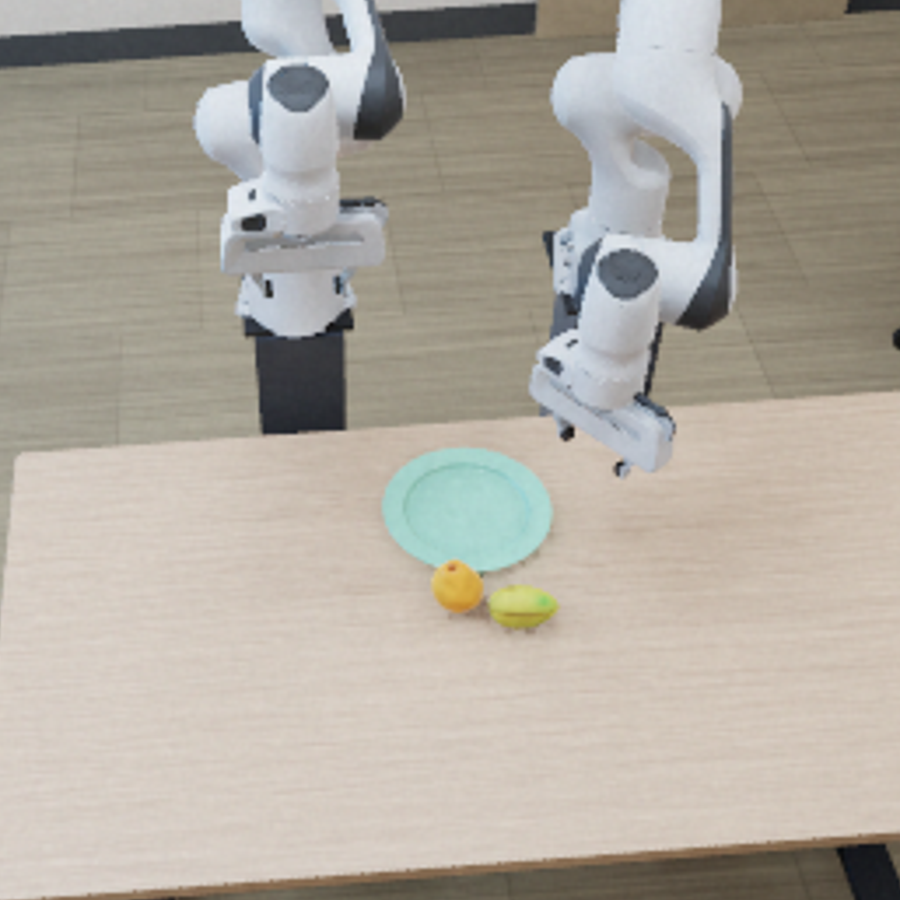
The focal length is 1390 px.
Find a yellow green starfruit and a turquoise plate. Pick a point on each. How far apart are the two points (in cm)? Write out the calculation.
Yellow green starfruit: pixel (509, 604), depth ≈ 186.5 cm
Turquoise plate: pixel (457, 523), depth ≈ 202.8 cm
Offset in the image plane ≈ 12.1 cm
Depth offset = 202.8 − 186.5 = 16.3 cm
Straight-line distance = √(offset in the image plane² + depth offset²) = √(12.1² + 16.3²) = 20.3 cm
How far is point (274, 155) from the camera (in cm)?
156.0
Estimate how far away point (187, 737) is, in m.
1.804
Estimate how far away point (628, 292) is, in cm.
154.6
